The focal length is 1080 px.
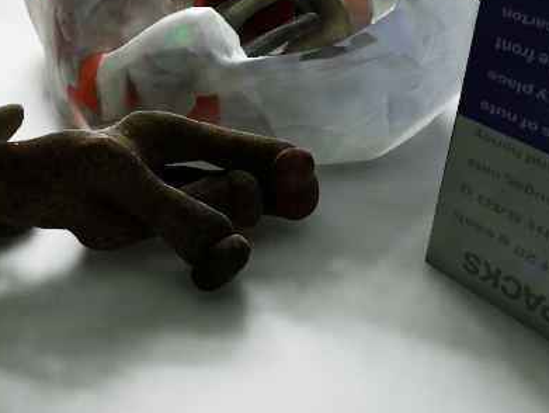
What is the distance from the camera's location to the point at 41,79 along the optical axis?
2.474 feet

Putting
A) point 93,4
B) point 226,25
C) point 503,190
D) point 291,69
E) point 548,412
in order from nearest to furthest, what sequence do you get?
1. point 548,412
2. point 503,190
3. point 291,69
4. point 226,25
5. point 93,4

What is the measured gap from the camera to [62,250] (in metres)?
0.55

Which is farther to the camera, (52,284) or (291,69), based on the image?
(291,69)

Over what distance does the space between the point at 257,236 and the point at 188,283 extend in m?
0.06

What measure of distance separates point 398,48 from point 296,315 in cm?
18.4

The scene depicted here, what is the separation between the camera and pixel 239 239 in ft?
1.70

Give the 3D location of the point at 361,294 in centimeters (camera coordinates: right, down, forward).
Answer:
(4.3, 4.3, 53.7)

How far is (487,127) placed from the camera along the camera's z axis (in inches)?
20.13

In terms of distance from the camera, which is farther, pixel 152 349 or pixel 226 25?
pixel 226 25

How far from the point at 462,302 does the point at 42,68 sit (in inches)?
14.95

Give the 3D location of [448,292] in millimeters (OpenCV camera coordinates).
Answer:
(87, 43, 546)

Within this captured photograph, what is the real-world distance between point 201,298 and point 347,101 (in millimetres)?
166

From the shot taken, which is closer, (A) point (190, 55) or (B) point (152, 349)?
(B) point (152, 349)

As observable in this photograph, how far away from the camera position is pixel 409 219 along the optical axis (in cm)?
61.3

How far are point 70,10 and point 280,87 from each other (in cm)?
17.8

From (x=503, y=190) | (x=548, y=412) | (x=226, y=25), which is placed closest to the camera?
(x=548, y=412)

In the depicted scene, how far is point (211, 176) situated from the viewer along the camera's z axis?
0.59 meters

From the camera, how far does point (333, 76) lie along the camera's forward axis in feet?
2.02

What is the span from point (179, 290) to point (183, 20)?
0.20m

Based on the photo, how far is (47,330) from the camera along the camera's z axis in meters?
0.48

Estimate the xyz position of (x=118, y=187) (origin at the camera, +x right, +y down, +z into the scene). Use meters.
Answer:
(-0.075, -0.009, 0.516)

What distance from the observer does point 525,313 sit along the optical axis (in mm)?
522
